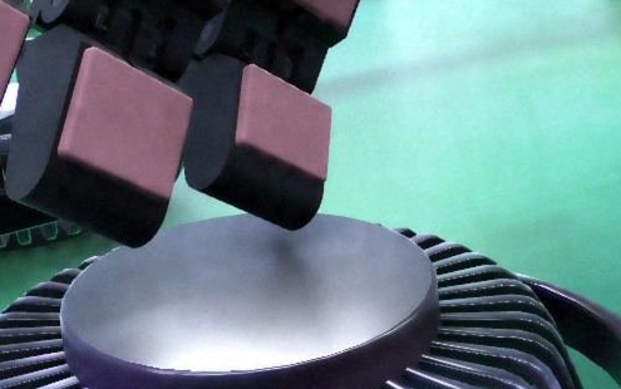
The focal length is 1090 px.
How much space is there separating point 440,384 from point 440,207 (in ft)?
0.641

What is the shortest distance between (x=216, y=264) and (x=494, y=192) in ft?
0.621

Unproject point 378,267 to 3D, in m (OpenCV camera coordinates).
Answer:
(0.013, 0.014, 0.215)

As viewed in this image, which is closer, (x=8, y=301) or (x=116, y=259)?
(x=116, y=259)

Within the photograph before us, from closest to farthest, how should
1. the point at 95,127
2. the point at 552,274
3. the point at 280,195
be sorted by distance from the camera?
the point at 95,127
the point at 280,195
the point at 552,274

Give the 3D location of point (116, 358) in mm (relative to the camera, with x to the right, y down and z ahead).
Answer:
(-34, 28, 188)

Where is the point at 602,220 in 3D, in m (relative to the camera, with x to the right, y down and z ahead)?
(0.096, 0.008, 0.360)

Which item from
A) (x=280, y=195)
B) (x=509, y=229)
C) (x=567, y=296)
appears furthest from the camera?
(x=509, y=229)

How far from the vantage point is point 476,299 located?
21.8 centimetres

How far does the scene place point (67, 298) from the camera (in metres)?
0.212

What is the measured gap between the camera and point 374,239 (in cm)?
22.8

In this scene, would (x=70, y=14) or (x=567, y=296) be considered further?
(x=567, y=296)

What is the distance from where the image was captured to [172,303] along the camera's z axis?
0.676 ft

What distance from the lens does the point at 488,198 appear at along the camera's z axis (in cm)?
38.5

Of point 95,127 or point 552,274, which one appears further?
point 552,274

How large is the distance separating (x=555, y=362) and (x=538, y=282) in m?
0.060

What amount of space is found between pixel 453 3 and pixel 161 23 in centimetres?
52.1

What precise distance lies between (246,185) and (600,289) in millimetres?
140

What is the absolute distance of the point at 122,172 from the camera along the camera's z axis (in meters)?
0.190

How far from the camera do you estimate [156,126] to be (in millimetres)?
197

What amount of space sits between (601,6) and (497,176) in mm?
303

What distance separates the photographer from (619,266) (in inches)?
12.83

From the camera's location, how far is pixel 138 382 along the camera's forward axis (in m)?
0.185
